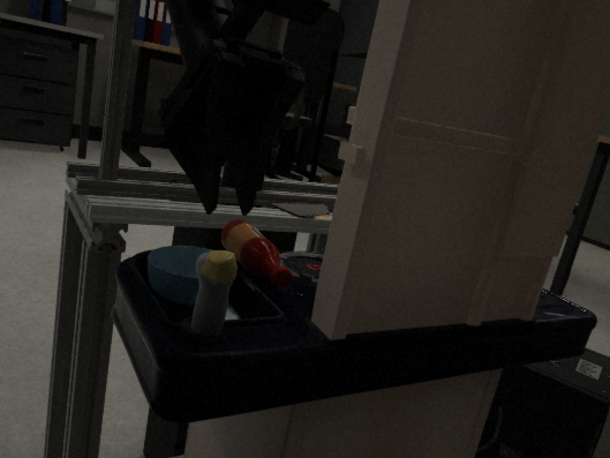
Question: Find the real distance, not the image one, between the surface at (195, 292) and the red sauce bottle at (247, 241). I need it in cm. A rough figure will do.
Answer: 7

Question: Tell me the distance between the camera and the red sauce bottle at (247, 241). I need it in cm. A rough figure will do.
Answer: 46

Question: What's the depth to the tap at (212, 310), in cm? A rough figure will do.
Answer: 33

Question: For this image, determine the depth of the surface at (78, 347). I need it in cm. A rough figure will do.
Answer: 63

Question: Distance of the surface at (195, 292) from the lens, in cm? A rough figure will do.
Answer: 41

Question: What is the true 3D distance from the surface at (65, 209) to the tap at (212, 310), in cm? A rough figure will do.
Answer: 52

